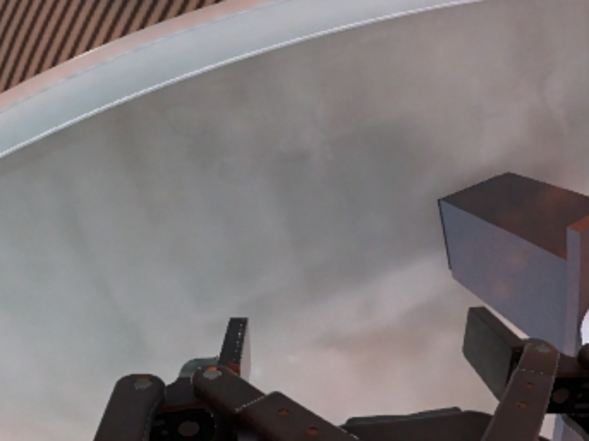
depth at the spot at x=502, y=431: 74 mm
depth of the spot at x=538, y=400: 82 mm
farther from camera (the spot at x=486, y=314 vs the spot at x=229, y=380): the spot at x=486, y=314
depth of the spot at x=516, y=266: 378 mm
